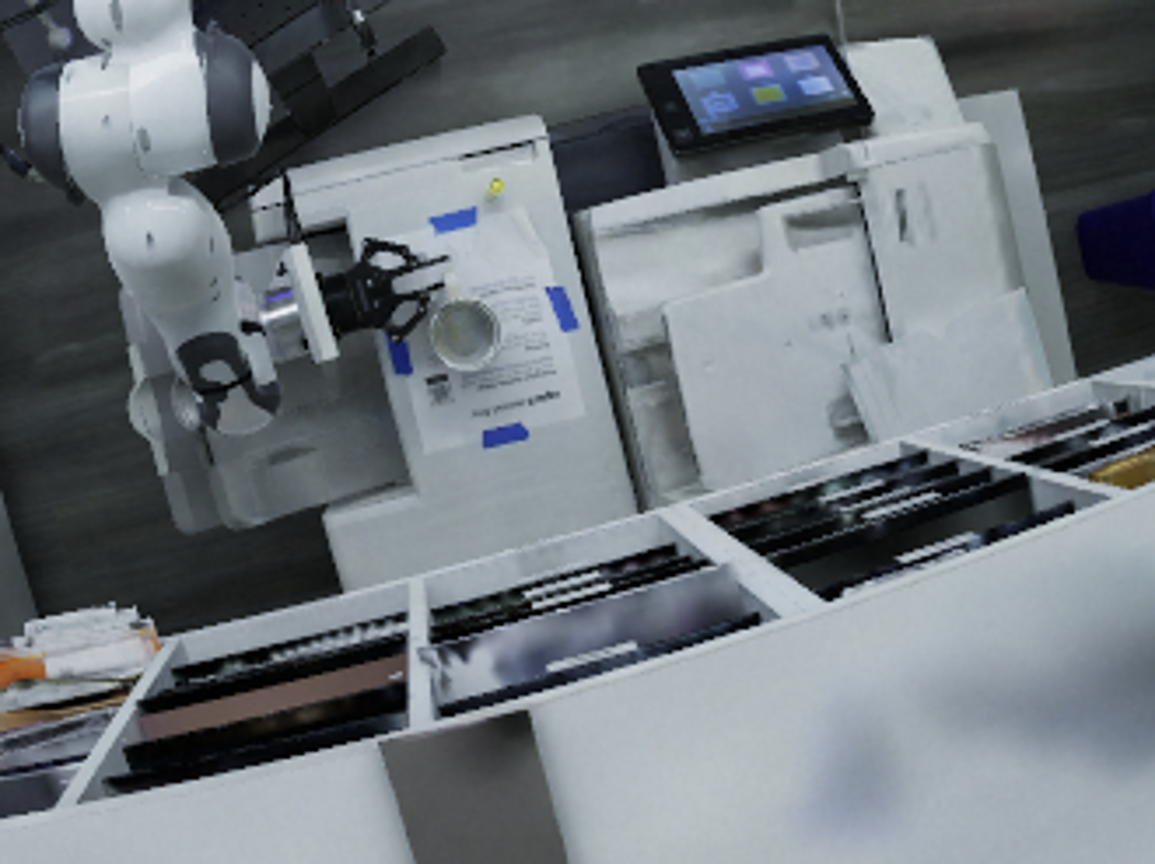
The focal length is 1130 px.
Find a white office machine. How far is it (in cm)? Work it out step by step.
Location: (876, 243)
Edges: (616, 359), (1021, 258)
Apparent size = √((1021 - 616)² + (359 - 258)²) = 417 px
True size ≈ 54.7 cm
Depth = focal length × true size / apparent size = 1130 × 54.7 / 417 = 148.2 cm
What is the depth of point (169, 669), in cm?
87.7
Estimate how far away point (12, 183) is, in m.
2.084
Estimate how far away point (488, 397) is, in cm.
142.3
